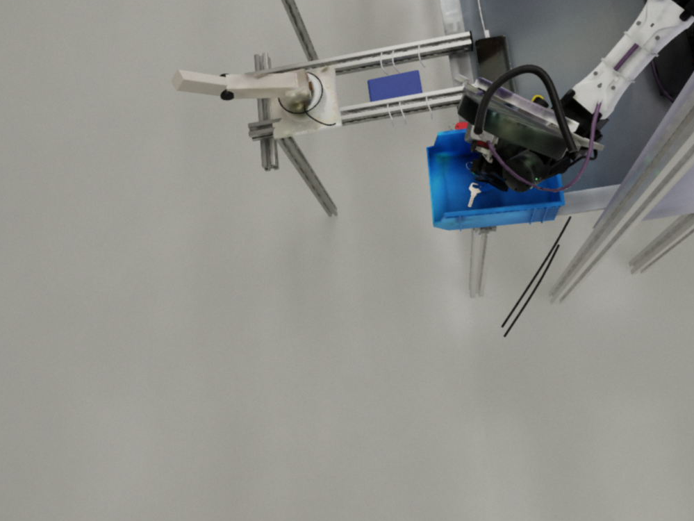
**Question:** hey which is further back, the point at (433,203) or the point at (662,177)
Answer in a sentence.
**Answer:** Checking the point at (433,203) against the point at (662,177), the farther from the camera turns out to be the point at (433,203).

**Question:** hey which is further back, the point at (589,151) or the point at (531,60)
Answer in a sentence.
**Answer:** Checking the point at (589,151) against the point at (531,60), the farther from the camera turns out to be the point at (531,60).

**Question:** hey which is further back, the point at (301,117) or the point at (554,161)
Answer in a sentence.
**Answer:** Checking the point at (301,117) against the point at (554,161), the farther from the camera turns out to be the point at (301,117).

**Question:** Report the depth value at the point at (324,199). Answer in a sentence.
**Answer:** The range from the camera to the point at (324,199) is 1.94 m.

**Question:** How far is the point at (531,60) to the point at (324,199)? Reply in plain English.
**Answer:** Straight-line distance, the point at (531,60) to the point at (324,199): 0.81 m.

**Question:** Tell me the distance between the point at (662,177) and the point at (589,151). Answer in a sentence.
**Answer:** The Euclidean distance from the point at (662,177) to the point at (589,151) measures 0.10 m.

